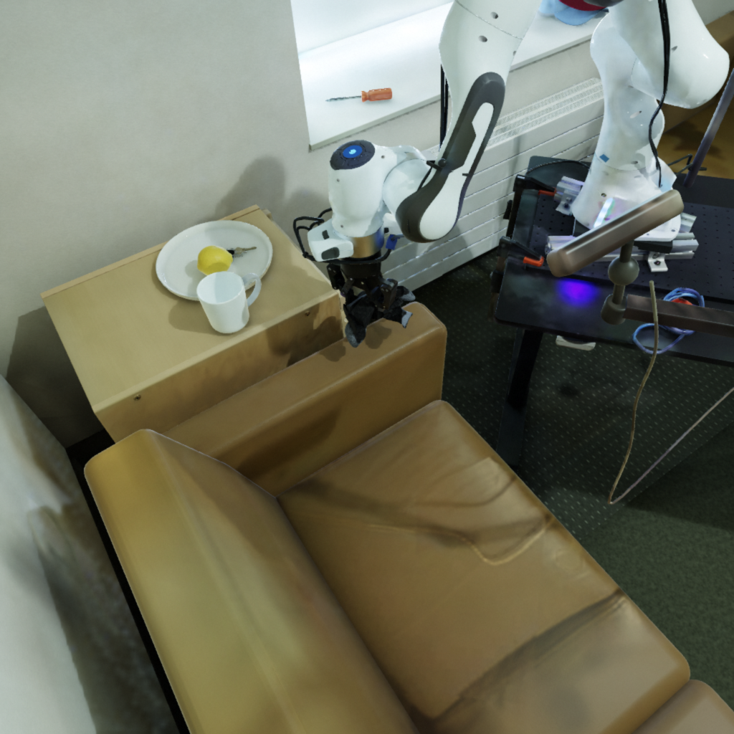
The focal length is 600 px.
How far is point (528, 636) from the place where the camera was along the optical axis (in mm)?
1097

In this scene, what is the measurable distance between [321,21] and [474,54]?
1178mm

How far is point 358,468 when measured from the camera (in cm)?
133.6

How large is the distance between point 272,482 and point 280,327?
335 millimetres

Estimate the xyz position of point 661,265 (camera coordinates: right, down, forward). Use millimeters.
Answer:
(626, -215, 1270)

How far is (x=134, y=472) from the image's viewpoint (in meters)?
0.898

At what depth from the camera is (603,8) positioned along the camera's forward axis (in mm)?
1929

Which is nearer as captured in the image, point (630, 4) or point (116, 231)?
point (630, 4)

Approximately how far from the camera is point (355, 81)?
179.7 cm

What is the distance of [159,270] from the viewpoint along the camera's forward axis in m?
1.345

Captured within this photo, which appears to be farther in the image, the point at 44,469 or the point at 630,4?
the point at 44,469

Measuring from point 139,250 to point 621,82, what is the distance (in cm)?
114.4

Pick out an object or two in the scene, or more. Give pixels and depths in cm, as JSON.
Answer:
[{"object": "yellow lemon", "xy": [223, 259], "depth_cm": 129.7}, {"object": "white mug", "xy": [219, 294], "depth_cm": 124.1}]

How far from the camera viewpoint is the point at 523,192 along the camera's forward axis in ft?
4.837

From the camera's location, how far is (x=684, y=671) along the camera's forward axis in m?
1.071

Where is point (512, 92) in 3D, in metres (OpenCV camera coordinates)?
(0.465, -0.877, 1.907)

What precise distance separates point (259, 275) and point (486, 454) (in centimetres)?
64.1
